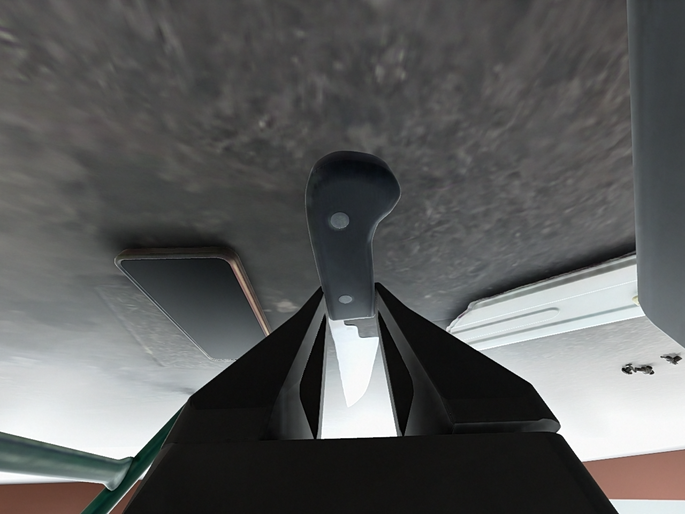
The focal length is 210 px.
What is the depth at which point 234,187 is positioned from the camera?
0.415ft

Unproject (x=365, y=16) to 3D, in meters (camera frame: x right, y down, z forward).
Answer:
(0.009, -0.096, 0.083)

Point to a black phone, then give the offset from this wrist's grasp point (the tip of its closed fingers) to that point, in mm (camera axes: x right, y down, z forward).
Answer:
[196, 278], offset (-119, -3, 47)

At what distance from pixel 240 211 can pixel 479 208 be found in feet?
0.528

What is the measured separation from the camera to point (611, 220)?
0.150m

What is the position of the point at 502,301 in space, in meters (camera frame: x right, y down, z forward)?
(0.150, 0.042, 0.194)

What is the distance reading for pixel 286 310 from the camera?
0.213 meters

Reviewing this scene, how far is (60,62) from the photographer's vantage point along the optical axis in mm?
89

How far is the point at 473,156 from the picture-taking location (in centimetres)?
11.8

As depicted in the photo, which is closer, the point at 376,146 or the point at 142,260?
the point at 376,146

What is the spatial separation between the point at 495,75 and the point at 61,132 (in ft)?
0.706

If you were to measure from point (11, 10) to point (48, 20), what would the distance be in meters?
0.012

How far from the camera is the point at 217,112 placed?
10.2cm

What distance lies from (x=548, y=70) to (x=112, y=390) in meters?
0.627

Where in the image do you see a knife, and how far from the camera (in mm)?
[339,215], 70 mm

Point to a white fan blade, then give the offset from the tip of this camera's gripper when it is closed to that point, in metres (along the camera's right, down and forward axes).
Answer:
(604,293), offset (0.234, 0.013, 0.072)

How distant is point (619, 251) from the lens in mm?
171

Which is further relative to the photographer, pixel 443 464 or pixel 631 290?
pixel 631 290

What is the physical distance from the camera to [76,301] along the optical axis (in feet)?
0.635

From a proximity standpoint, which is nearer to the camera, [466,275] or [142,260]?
[142,260]
